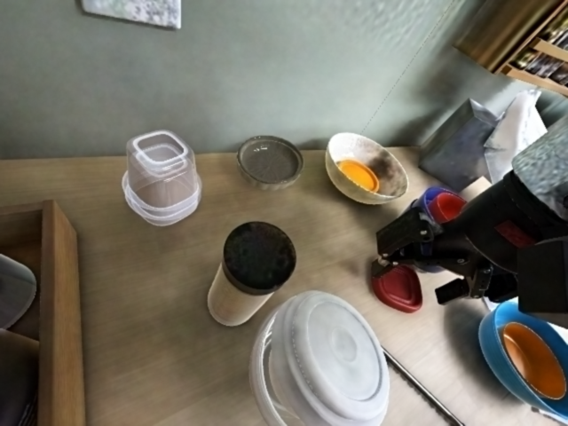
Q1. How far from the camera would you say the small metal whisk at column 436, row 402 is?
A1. 237 millimeters.

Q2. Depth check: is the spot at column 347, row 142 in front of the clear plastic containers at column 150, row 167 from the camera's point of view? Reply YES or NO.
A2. NO.

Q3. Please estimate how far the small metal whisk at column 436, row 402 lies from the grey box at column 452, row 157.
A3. 433 millimeters.

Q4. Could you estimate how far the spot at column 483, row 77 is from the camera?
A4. 504 millimeters.

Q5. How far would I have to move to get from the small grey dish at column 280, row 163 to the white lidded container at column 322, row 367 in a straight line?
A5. 285 millimeters.

